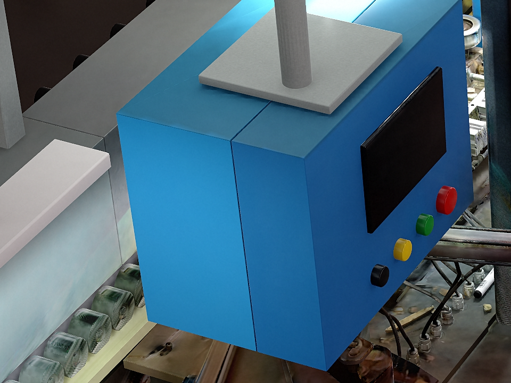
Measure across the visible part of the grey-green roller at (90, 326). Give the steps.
Real span ≈ 6.7 cm
Endpoints: (75, 313), (107, 342)
Span in pixels = √((107 - 75)² + (342 - 313)²) = 43 px
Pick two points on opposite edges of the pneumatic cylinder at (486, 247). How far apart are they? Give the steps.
Real span ≈ 5.8 cm
Endpoints: (485, 264), (488, 227)
Span in pixels = √((488 - 485)² + (264 - 227)²) = 37 px
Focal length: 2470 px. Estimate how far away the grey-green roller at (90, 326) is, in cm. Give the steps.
Depth = focal length × real span / span in pixels = 2470 × 6.7 / 43 = 384.9 cm
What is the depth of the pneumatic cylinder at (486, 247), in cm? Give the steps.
Depth = focal length × real span / span in pixels = 2470 × 5.8 / 37 = 387.2 cm
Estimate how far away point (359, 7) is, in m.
3.400
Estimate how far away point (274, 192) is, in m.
3.151
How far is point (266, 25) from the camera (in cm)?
334.1
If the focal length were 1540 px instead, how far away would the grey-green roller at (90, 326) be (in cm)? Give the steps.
Depth = focal length × real span / span in pixels = 1540 × 6.7 / 43 = 240.0 cm
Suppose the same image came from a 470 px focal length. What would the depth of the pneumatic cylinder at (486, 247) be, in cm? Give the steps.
Depth = focal length × real span / span in pixels = 470 × 5.8 / 37 = 73.7 cm
